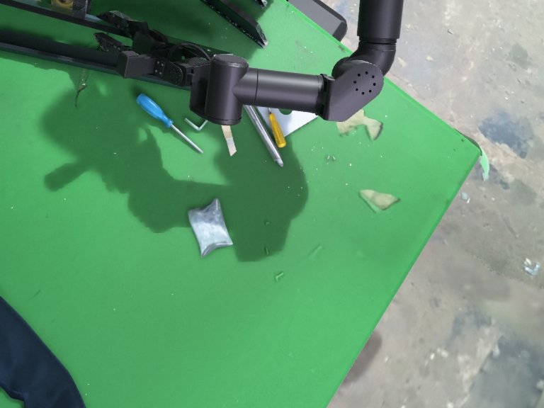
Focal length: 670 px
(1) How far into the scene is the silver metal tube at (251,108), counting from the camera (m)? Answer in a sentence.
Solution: From the viewpoint of this photo, the silver metal tube at (251,108) is 1.55 m away.
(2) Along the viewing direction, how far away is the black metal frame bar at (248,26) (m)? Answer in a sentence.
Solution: From the lens, the black metal frame bar at (248,26) is about 1.59 m away.
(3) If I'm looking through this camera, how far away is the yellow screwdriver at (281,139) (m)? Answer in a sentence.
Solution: From the lens, the yellow screwdriver at (281,139) is about 1.54 m away.
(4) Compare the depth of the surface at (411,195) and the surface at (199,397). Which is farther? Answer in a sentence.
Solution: Between the surface at (411,195) and the surface at (199,397), the greater distance from the camera belongs to the surface at (411,195).
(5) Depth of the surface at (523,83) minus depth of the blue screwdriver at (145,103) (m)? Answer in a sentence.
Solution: Relative to the blue screwdriver at (145,103), the surface at (523,83) is further back by 1.30 m.
